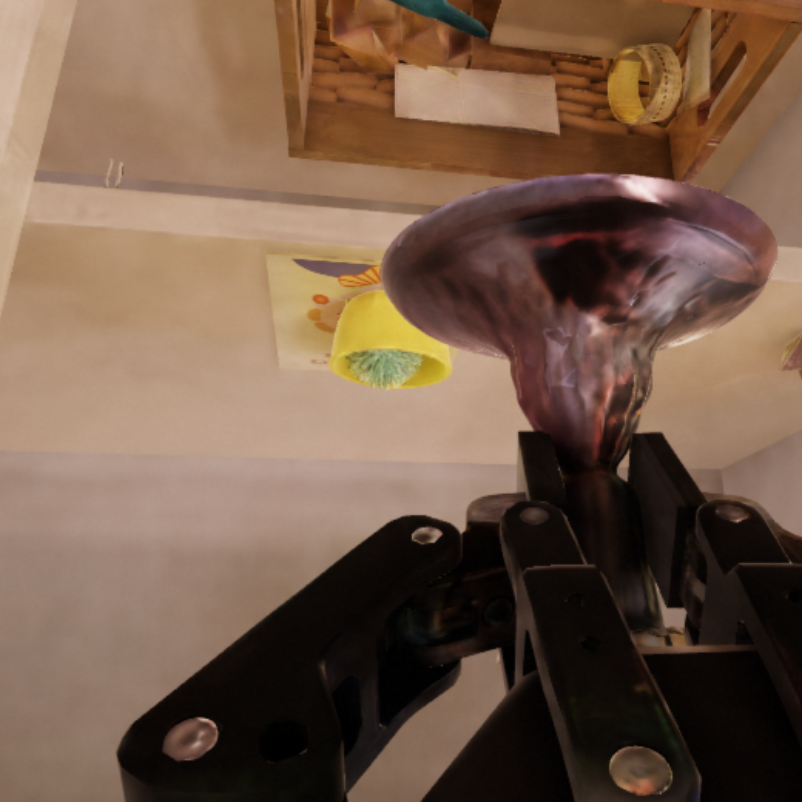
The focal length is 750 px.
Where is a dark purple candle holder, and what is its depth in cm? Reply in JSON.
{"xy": [602, 284], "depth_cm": 15.7}
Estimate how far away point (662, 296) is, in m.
0.16
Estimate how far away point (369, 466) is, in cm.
69.4
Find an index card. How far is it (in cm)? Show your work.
Location: (485, 105)
Endpoints: (395, 91), (556, 106)
Apparent size = √((556 - 395)² + (106 - 91)²) = 162 px
Actual size ≈ 12.1 cm
Distance = focal length · actual size / apparent size = 750 · 12.1 / 162 = 56.0 cm
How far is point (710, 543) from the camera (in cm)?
12.1
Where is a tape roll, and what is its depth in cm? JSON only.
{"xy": [623, 104], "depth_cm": 56.8}
